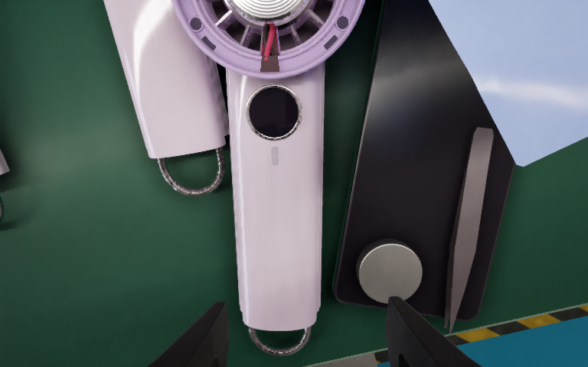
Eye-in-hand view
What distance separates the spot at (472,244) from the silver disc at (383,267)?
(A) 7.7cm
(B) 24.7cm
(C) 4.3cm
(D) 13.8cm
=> C
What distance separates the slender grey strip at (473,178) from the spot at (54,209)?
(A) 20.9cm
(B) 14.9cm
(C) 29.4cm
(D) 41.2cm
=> A
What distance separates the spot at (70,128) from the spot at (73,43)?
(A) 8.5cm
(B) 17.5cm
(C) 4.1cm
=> C
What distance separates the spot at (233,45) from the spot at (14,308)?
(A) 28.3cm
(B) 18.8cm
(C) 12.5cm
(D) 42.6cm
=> B
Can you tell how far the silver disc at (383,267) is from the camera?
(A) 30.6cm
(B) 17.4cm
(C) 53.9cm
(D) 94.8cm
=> B
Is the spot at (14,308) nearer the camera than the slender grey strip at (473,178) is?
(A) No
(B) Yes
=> A
